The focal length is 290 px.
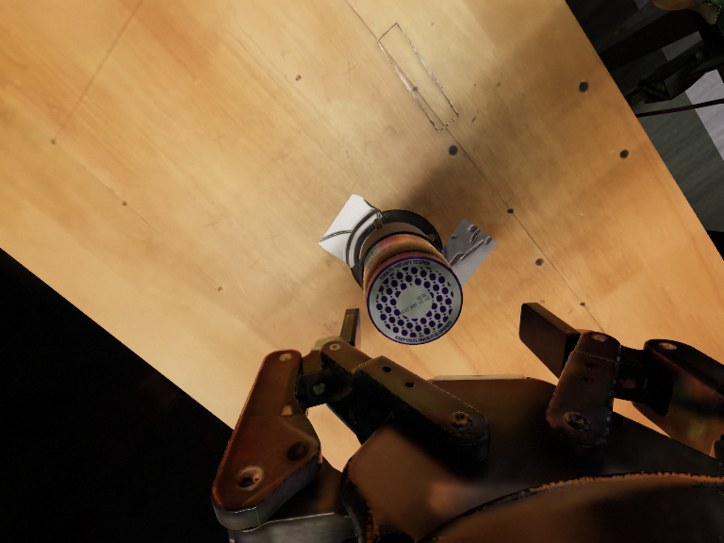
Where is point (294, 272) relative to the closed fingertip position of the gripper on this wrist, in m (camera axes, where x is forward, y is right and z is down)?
(0.164, -0.121, -0.022)

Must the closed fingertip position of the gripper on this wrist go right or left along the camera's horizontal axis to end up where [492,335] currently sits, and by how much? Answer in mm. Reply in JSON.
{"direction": "right", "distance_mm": 118}

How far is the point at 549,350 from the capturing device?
130 millimetres

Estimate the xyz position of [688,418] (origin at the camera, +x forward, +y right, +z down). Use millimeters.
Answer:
(87, 100, 45)

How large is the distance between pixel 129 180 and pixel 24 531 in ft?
1.66

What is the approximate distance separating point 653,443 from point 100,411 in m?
0.75

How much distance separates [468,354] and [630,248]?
214mm

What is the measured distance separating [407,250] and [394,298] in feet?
0.12

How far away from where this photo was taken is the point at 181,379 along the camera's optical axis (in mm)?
377

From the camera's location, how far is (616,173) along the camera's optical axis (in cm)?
29.8

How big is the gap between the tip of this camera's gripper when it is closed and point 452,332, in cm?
20.1

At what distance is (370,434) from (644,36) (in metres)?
1.16

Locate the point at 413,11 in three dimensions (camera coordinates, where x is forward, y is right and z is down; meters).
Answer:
(0.262, 0.047, -0.237)

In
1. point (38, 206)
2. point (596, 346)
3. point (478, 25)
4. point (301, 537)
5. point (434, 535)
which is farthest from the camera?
point (38, 206)

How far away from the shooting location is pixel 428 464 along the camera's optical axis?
66 millimetres

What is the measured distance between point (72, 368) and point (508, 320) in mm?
748

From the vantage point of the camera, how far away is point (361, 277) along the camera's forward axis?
264 millimetres

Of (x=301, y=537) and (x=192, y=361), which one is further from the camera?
(x=192, y=361)

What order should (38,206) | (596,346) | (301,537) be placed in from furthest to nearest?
(38,206)
(596,346)
(301,537)

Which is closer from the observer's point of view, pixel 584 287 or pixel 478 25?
pixel 478 25

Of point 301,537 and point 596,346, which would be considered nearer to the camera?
point 301,537

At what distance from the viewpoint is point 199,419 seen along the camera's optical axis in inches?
22.81

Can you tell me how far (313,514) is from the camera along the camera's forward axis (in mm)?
62

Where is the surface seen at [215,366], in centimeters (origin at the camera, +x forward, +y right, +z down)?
(37.0, -19.0, 12.2)

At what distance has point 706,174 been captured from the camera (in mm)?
1103

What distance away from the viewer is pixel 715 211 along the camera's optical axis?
1.14m

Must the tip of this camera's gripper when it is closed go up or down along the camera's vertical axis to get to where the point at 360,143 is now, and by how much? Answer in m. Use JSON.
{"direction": "up", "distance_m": 0.154}
